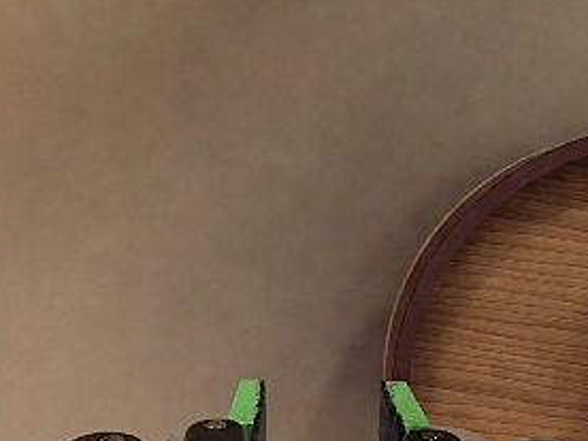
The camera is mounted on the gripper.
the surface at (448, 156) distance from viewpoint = 28.6 cm.
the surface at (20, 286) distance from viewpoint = 29.2 cm.
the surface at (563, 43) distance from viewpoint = 28.4 cm.
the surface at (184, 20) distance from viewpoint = 28.9 cm.
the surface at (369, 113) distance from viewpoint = 28.7 cm.
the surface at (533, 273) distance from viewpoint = 23.5 cm.
